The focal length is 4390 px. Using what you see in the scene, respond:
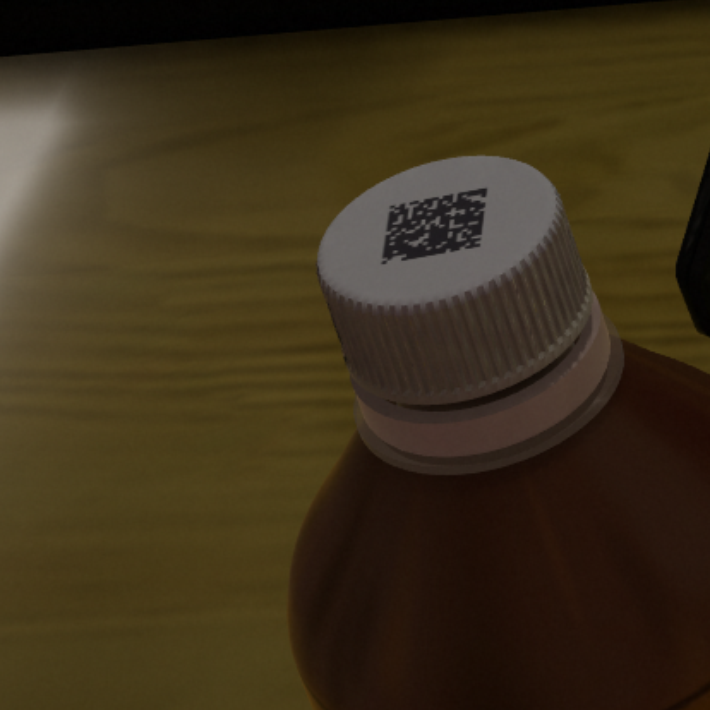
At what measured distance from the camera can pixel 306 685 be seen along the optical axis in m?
0.518

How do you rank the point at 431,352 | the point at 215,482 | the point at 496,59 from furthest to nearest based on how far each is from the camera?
the point at 496,59
the point at 215,482
the point at 431,352

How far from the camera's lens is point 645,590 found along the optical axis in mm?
495

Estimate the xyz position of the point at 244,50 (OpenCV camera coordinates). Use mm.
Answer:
(-23, -63, 908)

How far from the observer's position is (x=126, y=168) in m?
0.884

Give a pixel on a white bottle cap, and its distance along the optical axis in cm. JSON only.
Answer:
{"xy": [417, 273], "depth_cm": 48.8}

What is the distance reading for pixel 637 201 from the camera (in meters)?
0.823

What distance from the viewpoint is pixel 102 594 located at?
0.773m

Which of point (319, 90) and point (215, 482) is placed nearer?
point (215, 482)

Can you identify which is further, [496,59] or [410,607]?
[496,59]

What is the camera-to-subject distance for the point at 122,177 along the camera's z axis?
882mm

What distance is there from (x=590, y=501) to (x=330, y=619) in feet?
0.116

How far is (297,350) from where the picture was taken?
2.676 ft

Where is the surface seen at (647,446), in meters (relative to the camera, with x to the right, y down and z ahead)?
(0.033, 0.010, 0.501)

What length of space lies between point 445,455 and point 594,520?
0.060ft

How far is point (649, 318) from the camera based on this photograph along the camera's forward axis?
792mm

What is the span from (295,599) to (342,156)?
35.3 centimetres

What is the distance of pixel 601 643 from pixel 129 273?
37.0 centimetres
